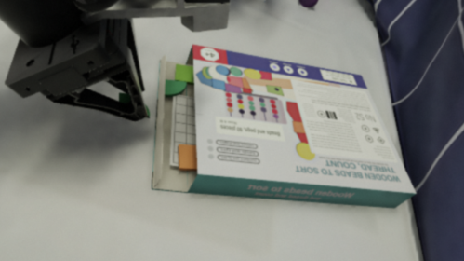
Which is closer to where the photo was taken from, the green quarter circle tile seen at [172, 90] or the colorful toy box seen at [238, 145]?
colorful toy box
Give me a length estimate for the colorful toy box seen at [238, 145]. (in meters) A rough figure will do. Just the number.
0.25
